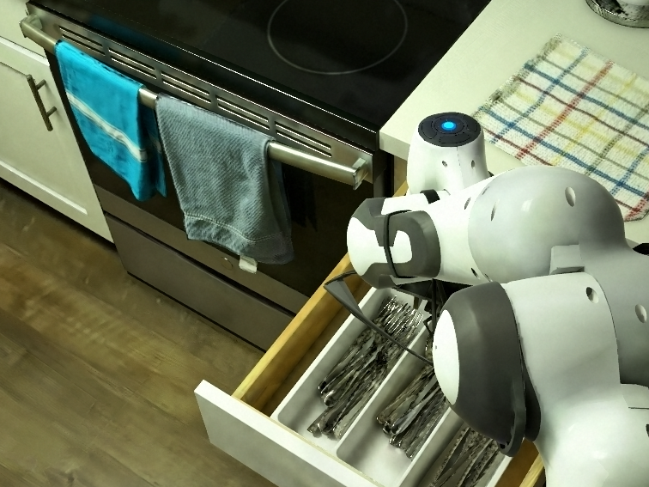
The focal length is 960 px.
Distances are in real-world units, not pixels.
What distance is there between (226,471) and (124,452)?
235 millimetres

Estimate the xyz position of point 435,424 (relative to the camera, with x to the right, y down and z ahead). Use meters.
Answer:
(0.146, 0.239, 1.268)

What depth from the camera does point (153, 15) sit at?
1609mm

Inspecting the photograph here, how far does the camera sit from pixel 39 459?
2.109 meters

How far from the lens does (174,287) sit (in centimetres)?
227.3

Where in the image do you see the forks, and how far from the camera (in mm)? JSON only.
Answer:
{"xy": [342, 363], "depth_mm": 1332}

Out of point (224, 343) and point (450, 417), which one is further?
point (224, 343)

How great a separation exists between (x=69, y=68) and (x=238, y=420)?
0.795 meters

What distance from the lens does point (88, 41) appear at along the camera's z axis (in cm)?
169.9

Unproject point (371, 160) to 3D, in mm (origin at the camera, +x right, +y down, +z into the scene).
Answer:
(71, -127, 1460)

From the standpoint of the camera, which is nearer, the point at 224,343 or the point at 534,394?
the point at 534,394

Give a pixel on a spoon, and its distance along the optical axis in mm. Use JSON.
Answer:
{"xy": [403, 420], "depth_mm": 1264}

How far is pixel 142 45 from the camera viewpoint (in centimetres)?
160.3

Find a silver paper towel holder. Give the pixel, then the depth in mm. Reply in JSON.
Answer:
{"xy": [616, 10], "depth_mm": 1513}

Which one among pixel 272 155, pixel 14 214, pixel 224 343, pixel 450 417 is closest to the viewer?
pixel 450 417

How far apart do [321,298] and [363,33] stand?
0.469 meters

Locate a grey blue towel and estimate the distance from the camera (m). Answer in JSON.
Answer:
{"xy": [223, 173], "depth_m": 1.599}

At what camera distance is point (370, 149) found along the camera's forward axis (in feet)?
4.786

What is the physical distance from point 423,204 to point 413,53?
0.540m

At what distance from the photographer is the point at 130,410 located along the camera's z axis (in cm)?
217.4

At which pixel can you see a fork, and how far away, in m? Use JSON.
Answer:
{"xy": [334, 399], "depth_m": 1.302}

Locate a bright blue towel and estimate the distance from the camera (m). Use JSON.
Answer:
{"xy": [99, 112], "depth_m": 1.716}

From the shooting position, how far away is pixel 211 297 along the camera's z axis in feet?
7.174
